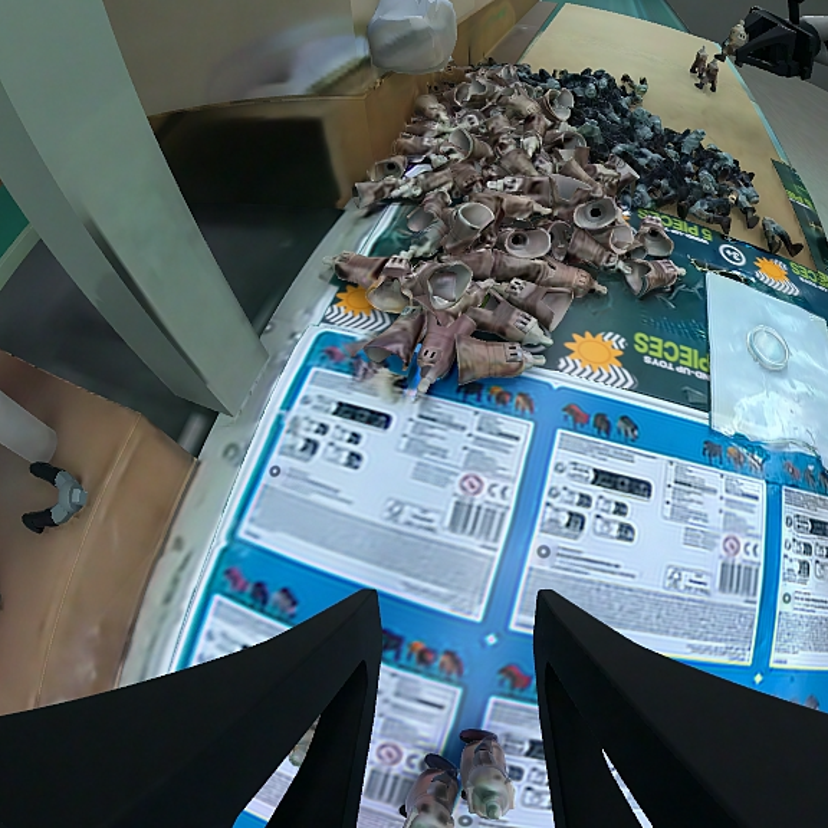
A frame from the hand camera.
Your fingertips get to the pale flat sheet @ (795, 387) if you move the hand 23 cm to the right, 2 cm up and 18 cm forward.
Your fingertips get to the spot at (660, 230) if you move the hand 14 cm to the right, 12 cm up and 25 cm forward.
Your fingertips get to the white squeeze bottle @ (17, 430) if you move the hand 21 cm to the left, 2 cm up and 6 cm forward.
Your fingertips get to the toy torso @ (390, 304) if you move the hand 5 cm to the left, 6 cm up and 21 cm forward.
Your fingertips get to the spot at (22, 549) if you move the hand 22 cm to the left, 4 cm down and 5 cm forward.
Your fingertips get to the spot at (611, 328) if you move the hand 9 cm to the right, 5 cm up and 21 cm forward.
